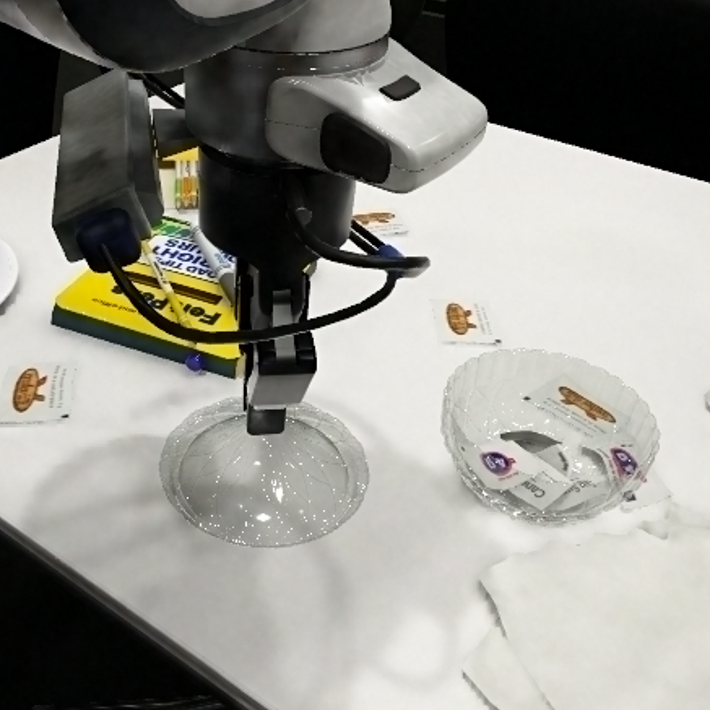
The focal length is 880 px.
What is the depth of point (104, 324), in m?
0.66
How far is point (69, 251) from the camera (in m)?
0.34
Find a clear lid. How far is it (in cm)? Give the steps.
Location: (306, 488)
Edges: (159, 465), (368, 481)
Size in pixels = √((368 - 159)² + (481 - 465)²) = 210 px
Real size ≈ 12.5 cm
Depth = focal length · real size / size in pixels = 880 · 12.5 / 210 = 52.4 cm
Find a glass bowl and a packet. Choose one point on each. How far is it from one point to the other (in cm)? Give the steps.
Glass bowl: at (577, 406), depth ≈ 57.3 cm
Packet: at (475, 329), depth ≈ 68.5 cm
Offset in the image plane ≈ 6.2 cm
Depth offset = 68.5 - 57.3 = 11.2 cm
Straight-line distance = √(offset in the image plane² + depth offset²) = √(6.2² + 11.2²) = 12.8 cm
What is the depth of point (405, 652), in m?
0.45
